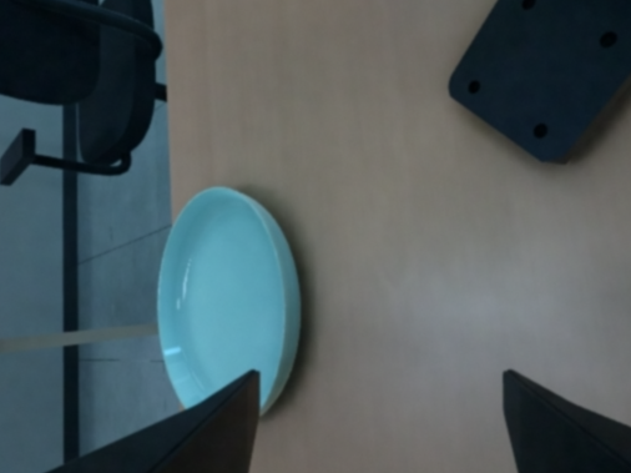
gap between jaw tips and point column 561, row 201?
4.8 in
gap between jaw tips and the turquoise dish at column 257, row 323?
8.9 in
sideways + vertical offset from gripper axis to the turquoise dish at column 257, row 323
left: 3.3 in, then down: 0.7 in
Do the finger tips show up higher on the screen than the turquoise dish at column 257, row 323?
no
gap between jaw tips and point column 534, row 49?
6.1 in
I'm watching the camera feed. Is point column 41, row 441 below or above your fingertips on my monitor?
below
